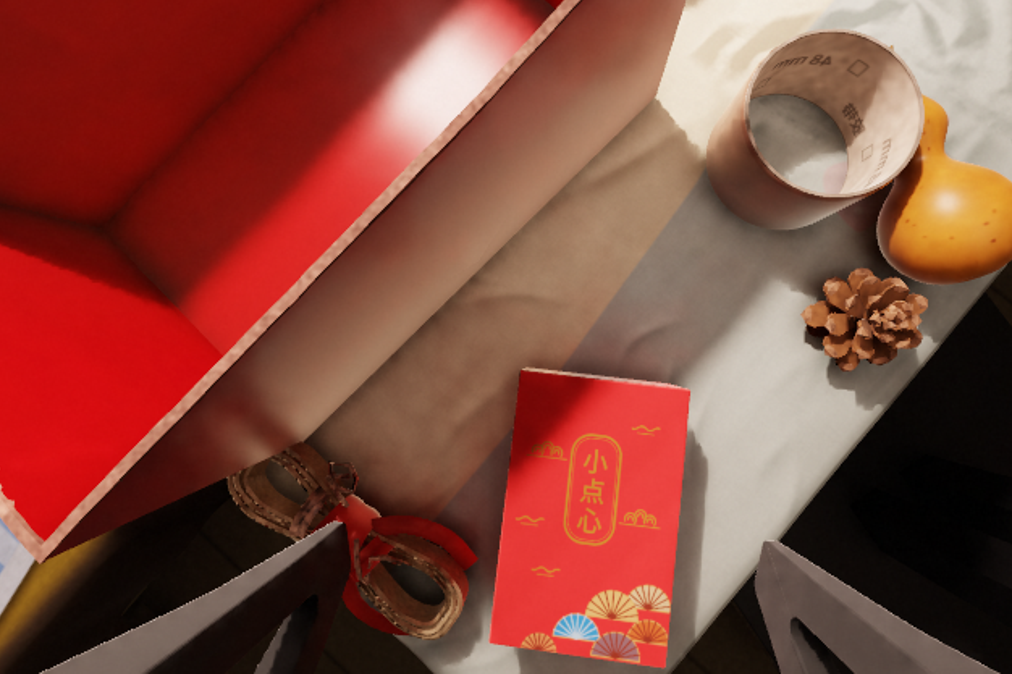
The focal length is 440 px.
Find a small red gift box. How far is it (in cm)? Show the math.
Location: (610, 589)
Opposite edges: (576, 656), (608, 376)
Size in pixels = √((608 - 576)² + (656 - 376)²) = 282 px
True size ≈ 12.1 cm
Depth = focal length × true size / size in pixels = 440 × 12.1 / 282 = 18.9 cm
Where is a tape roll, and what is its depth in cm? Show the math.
Location: (854, 78)
Opposite edges: (772, 50), (850, 204)
Size in pixels = √((850 - 772)² + (204 - 50)²) = 173 px
True size ≈ 7.8 cm
Depth = focal length × true size / size in pixels = 440 × 7.8 / 173 = 19.8 cm
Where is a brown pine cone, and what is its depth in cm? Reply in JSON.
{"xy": [865, 317], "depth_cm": 21.1}
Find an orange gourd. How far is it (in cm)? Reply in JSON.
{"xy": [972, 238], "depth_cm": 19.0}
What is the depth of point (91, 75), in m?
0.197
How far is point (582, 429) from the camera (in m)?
0.198
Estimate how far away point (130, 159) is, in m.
0.236
